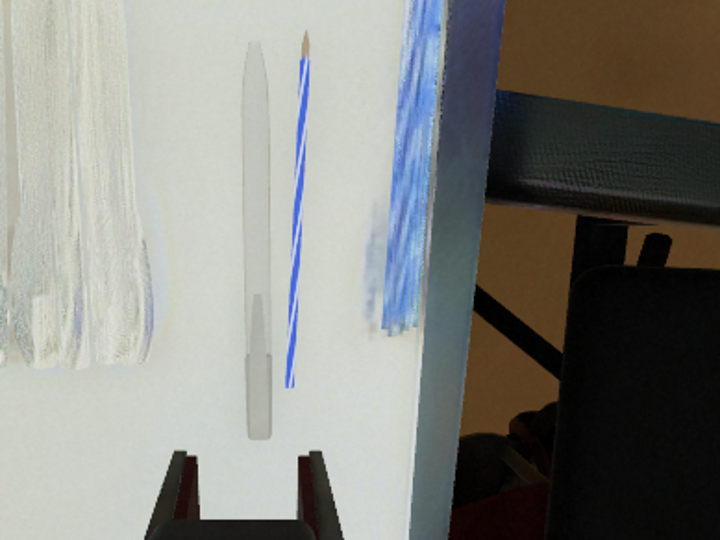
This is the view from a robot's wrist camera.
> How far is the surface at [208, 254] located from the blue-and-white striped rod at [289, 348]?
4.2 centimeters or so.
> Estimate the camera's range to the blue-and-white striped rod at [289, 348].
Depth: 20.5 centimeters.
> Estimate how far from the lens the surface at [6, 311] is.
Close to 18.8 centimeters.
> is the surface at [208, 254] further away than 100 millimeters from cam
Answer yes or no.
Yes.
